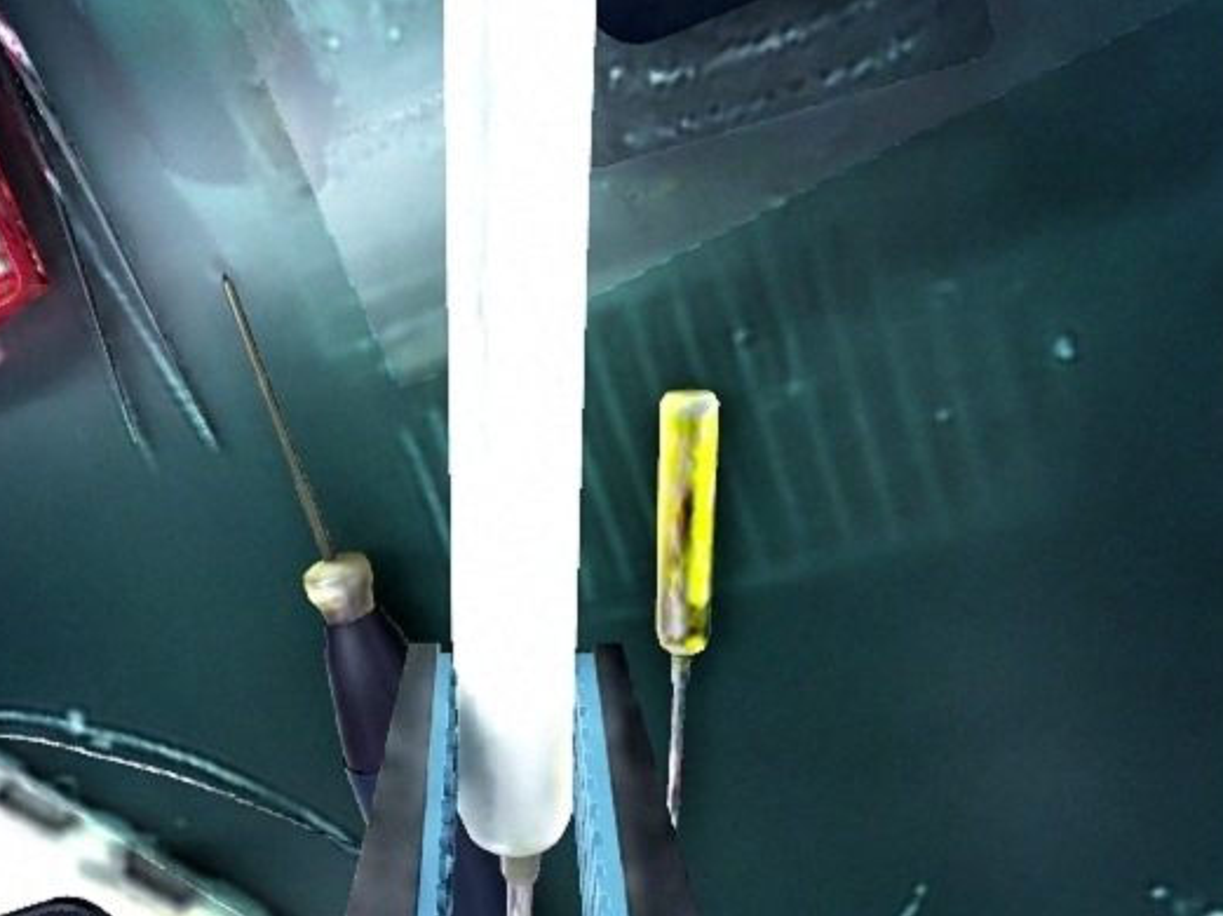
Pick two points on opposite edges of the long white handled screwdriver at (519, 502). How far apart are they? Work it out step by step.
Actual size ≈ 1.9 cm
Edges: (450, 502), (579, 502)
Size in the image = 579 − 450 = 129 px
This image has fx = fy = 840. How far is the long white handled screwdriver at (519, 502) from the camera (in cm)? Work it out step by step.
Depth = focal length × actual size / size in the image = 840 × 1.9 / 129 = 12.4 cm
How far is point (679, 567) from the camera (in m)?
0.226
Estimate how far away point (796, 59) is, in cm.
20.4
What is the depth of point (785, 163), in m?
0.210
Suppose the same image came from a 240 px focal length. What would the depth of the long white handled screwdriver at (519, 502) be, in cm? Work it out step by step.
Depth = focal length × actual size / size in the image = 240 × 1.9 / 129 = 3.5 cm
